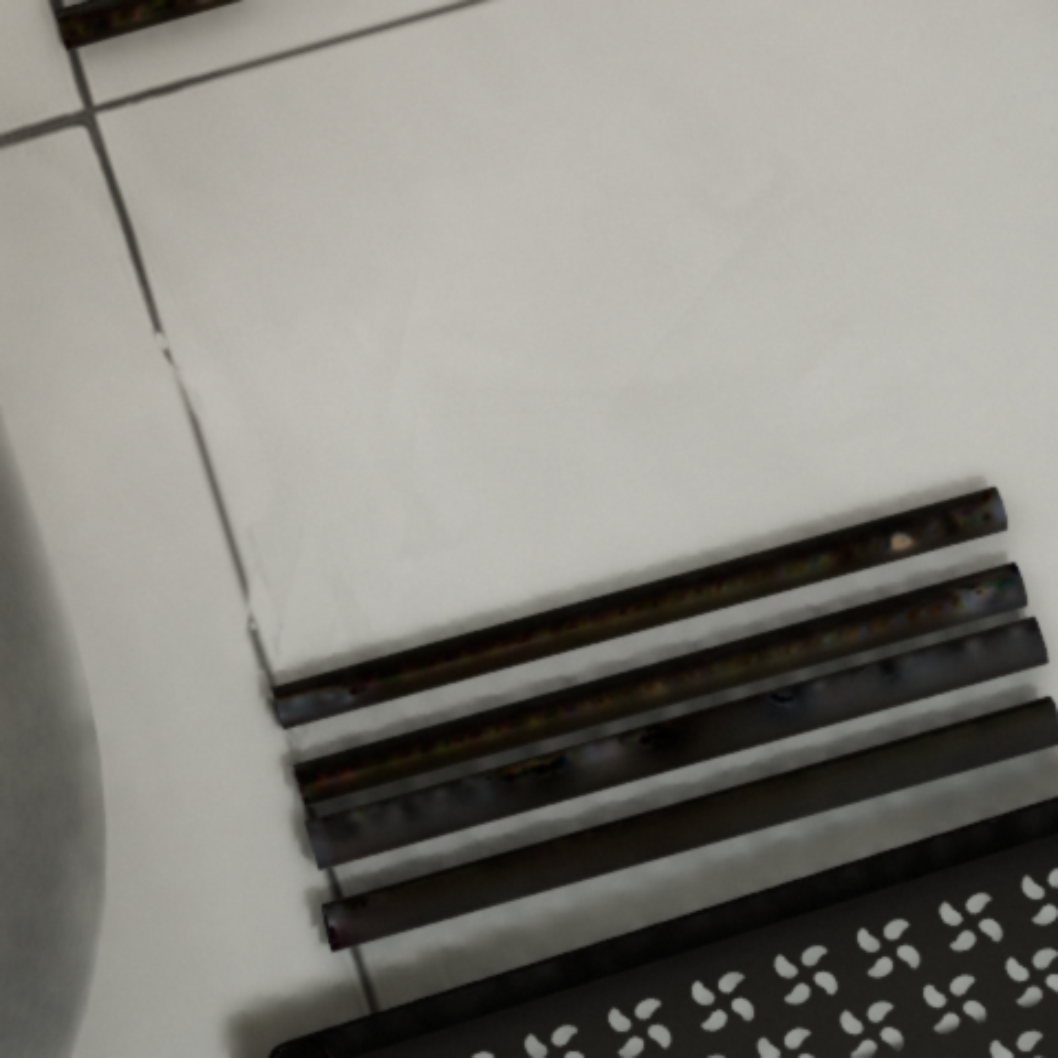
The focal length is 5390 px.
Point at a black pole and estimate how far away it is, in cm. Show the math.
Pixel: (620, 761)
Edges: (311, 846), (1044, 639)
Size in the image = sqrt((1044 - 311)**2 + (846 - 639)**2) = 762 px
Actual size ~ 28.1 cm
Depth = focal length * actual size / size in the image = 5390 * 28.1 / 762 = 198.8 cm
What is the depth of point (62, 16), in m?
2.10
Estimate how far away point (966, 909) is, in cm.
197.2
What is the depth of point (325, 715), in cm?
199.5
